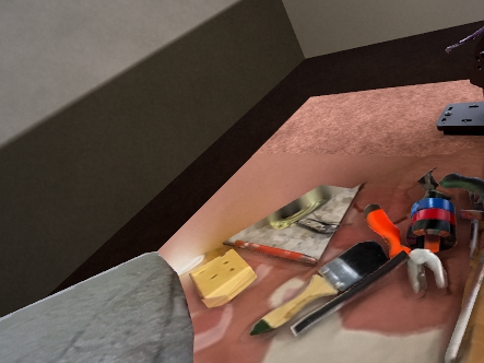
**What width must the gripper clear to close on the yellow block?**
81 mm

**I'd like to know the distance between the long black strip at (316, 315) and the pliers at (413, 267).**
121 mm

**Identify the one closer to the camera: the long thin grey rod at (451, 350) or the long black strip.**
the long thin grey rod

